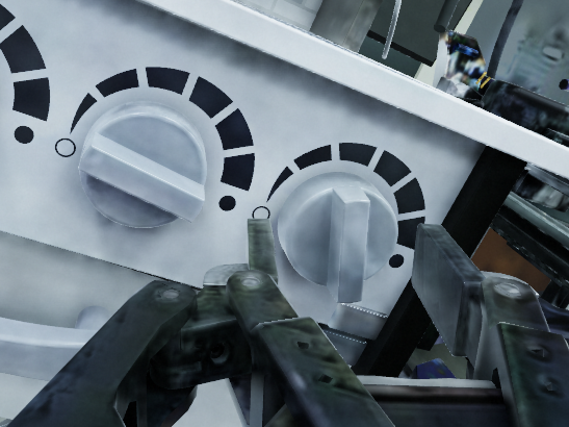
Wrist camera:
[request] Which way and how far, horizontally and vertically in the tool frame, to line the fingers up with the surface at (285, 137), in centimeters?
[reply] The gripper should go 2 centimeters to the left and 3 centimeters up.
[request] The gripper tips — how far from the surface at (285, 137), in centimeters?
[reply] Around 4 centimeters, I'd say.
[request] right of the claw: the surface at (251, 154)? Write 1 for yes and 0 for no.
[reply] 0
